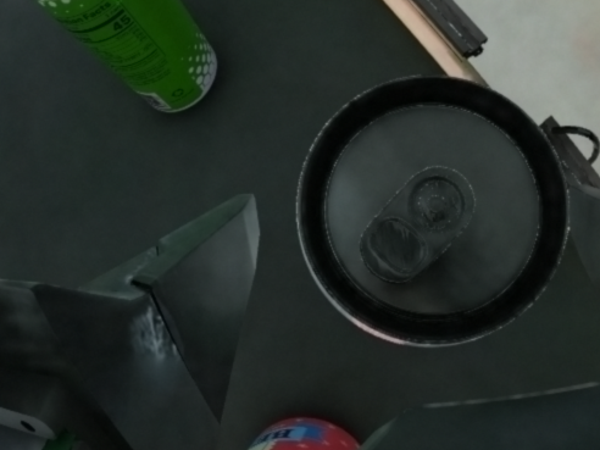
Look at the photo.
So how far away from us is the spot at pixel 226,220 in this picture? ~3.8 inches
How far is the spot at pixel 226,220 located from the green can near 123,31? ~5.3 inches
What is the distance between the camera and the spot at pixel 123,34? ~7.1 inches
